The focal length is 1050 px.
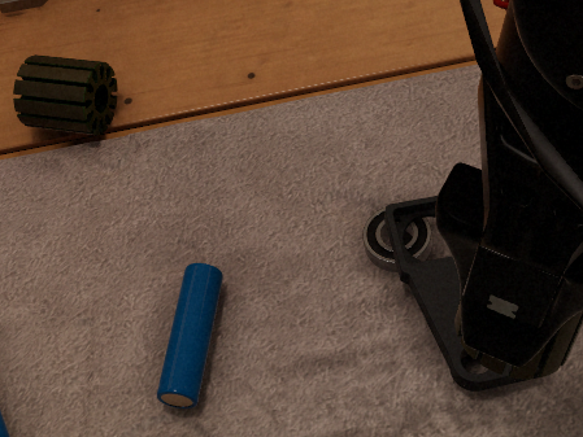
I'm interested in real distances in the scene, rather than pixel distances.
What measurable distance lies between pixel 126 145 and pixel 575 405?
0.265 meters

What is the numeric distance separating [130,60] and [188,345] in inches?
8.11

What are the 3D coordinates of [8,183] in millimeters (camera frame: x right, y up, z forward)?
(-152, 19, 559)

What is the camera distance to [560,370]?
455 millimetres

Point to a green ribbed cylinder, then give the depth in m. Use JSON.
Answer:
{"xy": [60, 84], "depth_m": 0.547}

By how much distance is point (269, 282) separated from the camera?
1.642 feet

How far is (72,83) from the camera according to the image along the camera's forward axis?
21.73 inches

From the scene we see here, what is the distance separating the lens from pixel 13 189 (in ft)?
1.823

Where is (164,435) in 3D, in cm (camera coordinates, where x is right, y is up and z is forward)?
(-5.6, -9.6, 46.9)

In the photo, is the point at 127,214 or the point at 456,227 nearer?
the point at 456,227

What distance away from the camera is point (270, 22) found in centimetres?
60.2

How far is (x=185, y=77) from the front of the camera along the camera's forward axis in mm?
588

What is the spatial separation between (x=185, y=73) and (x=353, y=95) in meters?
0.101

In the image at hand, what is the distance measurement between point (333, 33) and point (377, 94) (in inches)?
2.25

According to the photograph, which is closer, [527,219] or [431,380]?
[527,219]

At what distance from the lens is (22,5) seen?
63.7 centimetres

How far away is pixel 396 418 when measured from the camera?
1.491 feet

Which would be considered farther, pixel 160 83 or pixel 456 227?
pixel 160 83
